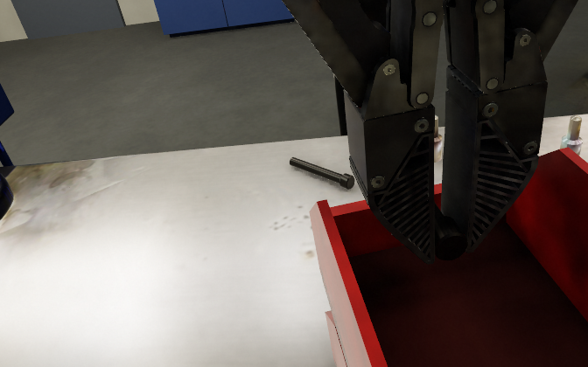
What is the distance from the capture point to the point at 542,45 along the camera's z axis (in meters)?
0.16

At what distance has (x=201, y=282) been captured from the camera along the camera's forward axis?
371mm

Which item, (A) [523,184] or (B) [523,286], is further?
(B) [523,286]

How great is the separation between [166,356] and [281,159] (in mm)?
220

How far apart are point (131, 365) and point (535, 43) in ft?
0.95

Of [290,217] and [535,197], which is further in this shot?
[290,217]

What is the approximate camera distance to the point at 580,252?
0.657 feet

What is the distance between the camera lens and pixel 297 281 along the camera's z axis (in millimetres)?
359

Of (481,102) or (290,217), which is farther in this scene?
(290,217)

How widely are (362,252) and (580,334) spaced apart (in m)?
0.10

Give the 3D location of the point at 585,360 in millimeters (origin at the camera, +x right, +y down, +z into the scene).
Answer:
(108, 66, 195)

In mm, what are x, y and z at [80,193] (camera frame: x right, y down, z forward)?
(-209, 10, 486)

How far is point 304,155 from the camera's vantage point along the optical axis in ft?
1.59

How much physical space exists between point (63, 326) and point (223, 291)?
0.12 meters

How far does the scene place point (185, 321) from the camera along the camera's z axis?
13.55 inches

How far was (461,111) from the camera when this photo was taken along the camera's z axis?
7.15 inches

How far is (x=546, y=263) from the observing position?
0.748ft

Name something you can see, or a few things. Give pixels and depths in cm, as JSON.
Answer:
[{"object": "long dark bolt", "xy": [348, 183], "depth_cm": 42.7}]
